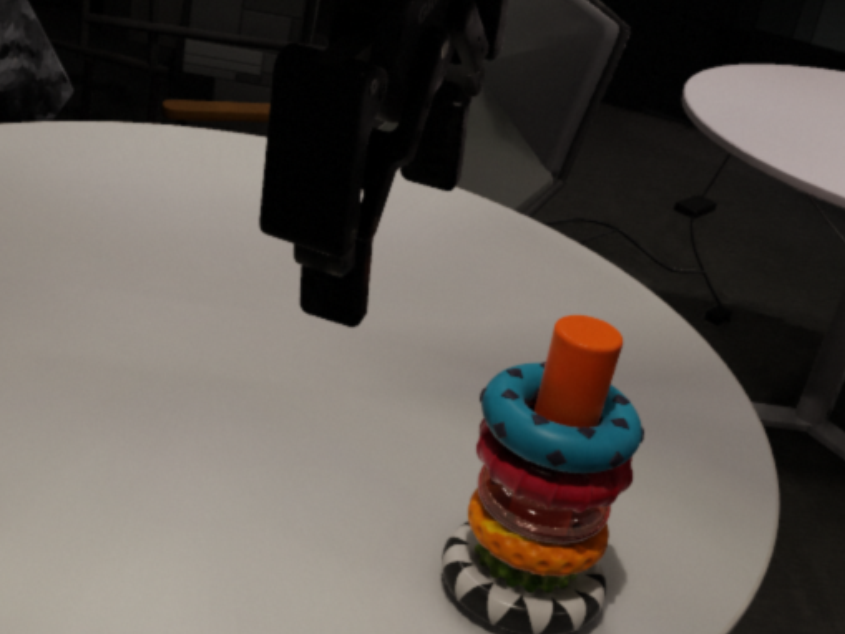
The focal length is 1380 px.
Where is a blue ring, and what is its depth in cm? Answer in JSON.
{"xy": [545, 437], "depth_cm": 78.4}
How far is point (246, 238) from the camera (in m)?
1.276
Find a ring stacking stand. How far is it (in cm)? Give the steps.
Position in the image: (468, 573)
Endpoints: (441, 562), (600, 610)
Size in the image = √((600 − 441)² + (610 − 562)²) = 166 px
Real size ≈ 10.2 cm
Depth = focal length × real size ÷ size in the image = 1380 × 10.2 ÷ 166 = 84.8 cm
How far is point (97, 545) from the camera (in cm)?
85.5
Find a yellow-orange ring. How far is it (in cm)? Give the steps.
Position in the image: (490, 538)
Endpoints: (468, 521), (602, 557)
Size in the image = √((602 − 468)² + (557 − 521)²) = 139 px
Real size ≈ 8.3 cm
Depth = focal length × real size ÷ size in the image = 1380 × 8.3 ÷ 139 = 82.4 cm
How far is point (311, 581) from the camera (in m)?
0.858
